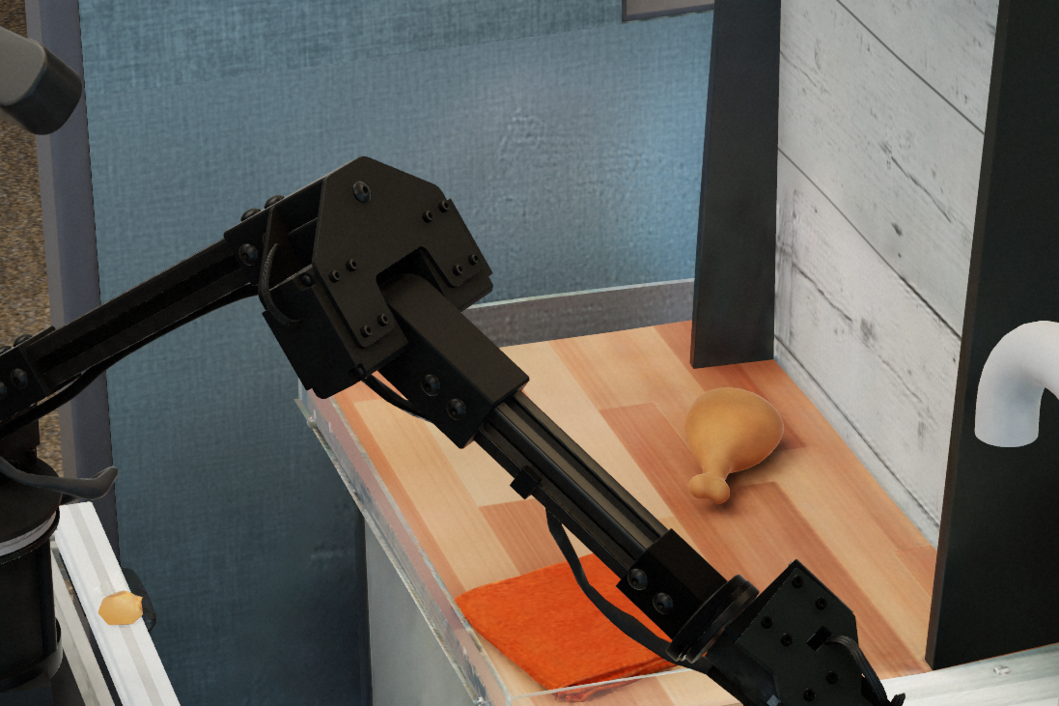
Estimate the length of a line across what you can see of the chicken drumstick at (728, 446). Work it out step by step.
Actual size ≈ 4.5 cm
Opposite edges: (689, 409), (750, 467)
Apparent size = √((750 - 689)² + (467 - 409)²) = 84 px
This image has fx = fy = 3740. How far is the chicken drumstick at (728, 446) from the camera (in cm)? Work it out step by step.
Distance = focal length × actual size / apparent size = 3740 × 4.5 / 84 = 200.4 cm
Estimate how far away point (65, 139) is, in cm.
189.5
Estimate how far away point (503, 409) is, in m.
1.45
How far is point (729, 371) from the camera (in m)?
1.99
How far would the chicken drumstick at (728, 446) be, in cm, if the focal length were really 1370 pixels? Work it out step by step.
Distance = focal length × actual size / apparent size = 1370 × 4.5 / 84 = 73.4 cm
